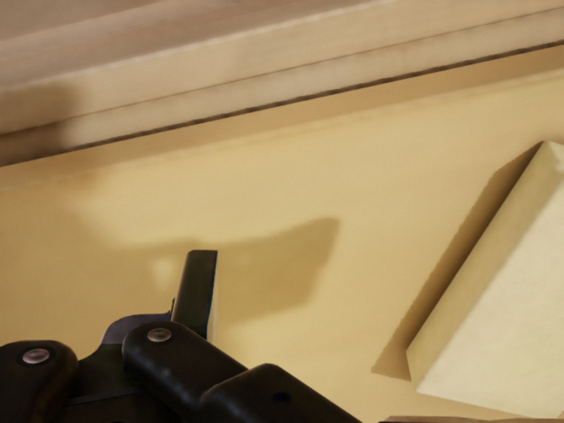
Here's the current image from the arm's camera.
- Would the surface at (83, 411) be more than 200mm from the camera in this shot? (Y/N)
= N
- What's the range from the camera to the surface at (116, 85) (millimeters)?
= 262
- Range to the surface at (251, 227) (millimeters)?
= 256
